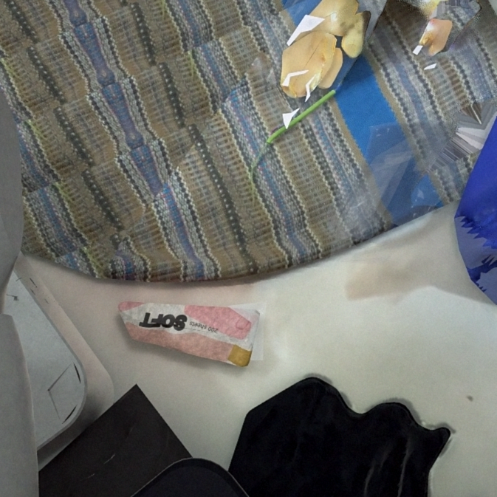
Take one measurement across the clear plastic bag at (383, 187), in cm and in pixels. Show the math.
Actual size ≈ 12.0 cm
Endpoints: (351, 171), (433, 211)
Size in pixels = √((433 - 351)² + (211 - 171)²) = 91 px
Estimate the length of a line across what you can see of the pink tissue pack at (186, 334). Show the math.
Actual size ≈ 16.9 cm
Endpoints: (129, 334), (263, 334)
Size in pixels = 263 - 129 = 134 px
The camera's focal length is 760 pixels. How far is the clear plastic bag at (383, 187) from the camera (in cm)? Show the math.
Depth = focal length · actual size / size in pixels = 760 · 12.0 / 91 = 100.2 cm
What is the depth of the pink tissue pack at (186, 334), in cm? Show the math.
Depth = focal length · actual size / size in pixels = 760 · 16.9 / 134 = 95.9 cm
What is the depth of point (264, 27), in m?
1.074
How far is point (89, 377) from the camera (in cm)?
77.5
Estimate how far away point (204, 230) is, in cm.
102.0
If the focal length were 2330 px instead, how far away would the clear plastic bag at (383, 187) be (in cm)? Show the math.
Depth = focal length · actual size / size in pixels = 2330 · 12.0 / 91 = 307.3 cm
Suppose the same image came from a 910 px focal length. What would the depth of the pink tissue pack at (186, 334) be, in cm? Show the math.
Depth = focal length · actual size / size in pixels = 910 · 16.9 / 134 = 114.8 cm
